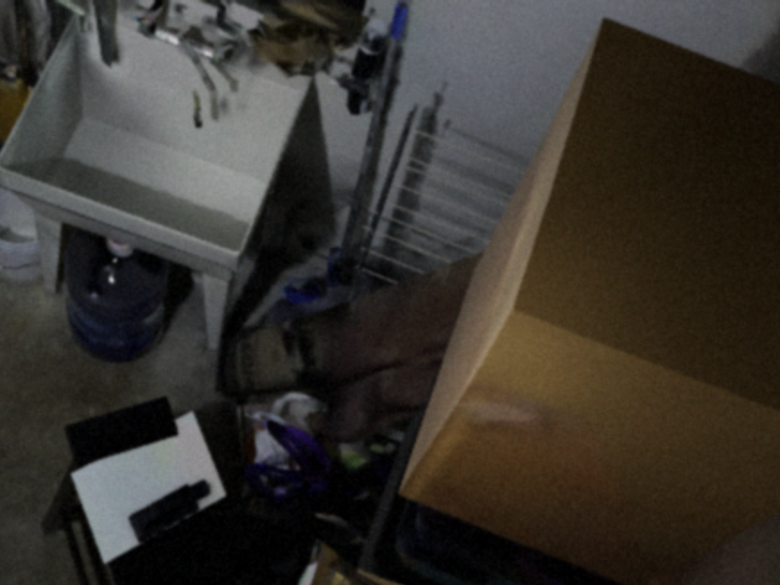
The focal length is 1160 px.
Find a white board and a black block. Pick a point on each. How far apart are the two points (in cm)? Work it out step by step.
White board: pixel (124, 474), depth ≈ 249.2 cm
Black block: pixel (164, 519), depth ≈ 245.4 cm
Gap in the image plane ≈ 12.7 cm
Depth gap = 249.2 - 245.4 = 3.8 cm
Distance = sqrt(gap in the image plane^2 + depth gap^2) = sqrt(12.7^2 + 3.8^2) = 13.3 cm
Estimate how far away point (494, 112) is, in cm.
270.3
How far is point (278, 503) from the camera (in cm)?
297.9
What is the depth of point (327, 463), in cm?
295.6
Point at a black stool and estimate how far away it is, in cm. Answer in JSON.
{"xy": [198, 573], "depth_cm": 242.4}
